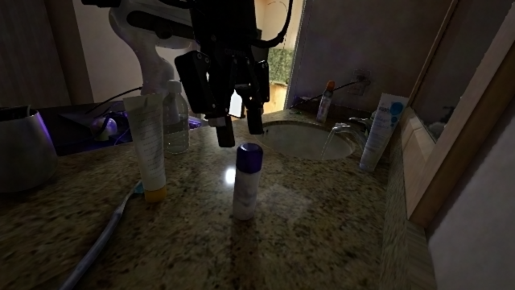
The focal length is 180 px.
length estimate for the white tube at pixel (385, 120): 0.179 m
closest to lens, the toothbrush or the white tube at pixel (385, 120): The toothbrush
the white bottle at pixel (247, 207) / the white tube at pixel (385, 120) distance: 0.393 m
